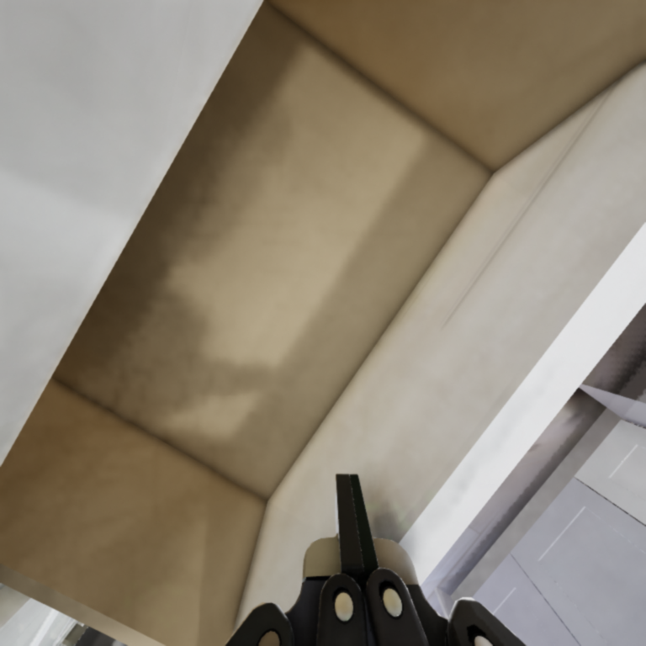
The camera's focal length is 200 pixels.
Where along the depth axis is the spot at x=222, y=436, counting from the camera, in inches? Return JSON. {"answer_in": 9}
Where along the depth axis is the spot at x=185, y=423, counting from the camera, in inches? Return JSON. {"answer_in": 9}
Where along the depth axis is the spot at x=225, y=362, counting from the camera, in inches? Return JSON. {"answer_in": 8}
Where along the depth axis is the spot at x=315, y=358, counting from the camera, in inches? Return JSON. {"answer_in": 8}
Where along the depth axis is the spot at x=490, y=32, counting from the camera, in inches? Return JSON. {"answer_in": 5}
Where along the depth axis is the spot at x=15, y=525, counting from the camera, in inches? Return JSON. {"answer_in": 5}
